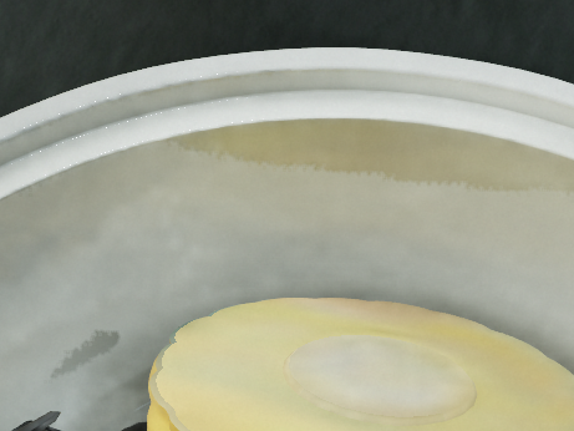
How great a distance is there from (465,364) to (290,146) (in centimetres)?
2.5

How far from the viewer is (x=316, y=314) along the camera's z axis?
3.70 inches

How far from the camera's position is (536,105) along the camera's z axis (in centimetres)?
7.7

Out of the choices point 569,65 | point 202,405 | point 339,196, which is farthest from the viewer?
point 569,65

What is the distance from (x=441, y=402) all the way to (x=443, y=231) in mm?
26

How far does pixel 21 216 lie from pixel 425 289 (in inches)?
2.04

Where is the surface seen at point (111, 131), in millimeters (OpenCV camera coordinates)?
(-15, -7, 81)

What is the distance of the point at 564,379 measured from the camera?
8.5 cm

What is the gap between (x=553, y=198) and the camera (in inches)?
3.33

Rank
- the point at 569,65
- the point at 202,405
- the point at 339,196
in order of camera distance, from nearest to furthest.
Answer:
the point at 202,405
the point at 339,196
the point at 569,65

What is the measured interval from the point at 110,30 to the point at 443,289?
108 millimetres

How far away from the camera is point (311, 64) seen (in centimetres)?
7.8

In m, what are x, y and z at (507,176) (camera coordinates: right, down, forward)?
(0.020, -0.004, 0.084)

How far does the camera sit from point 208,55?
0.625ft

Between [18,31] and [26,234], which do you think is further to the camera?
[18,31]

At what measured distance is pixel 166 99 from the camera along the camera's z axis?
8.0cm

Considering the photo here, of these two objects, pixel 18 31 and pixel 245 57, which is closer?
pixel 245 57

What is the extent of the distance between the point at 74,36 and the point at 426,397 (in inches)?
5.45

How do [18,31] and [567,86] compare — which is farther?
[18,31]

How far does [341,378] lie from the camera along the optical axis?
0.079 meters

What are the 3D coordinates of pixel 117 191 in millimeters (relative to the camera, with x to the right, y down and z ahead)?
(-15, -2, 86)

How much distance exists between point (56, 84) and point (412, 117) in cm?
12.4

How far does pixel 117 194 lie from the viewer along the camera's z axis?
0.087m
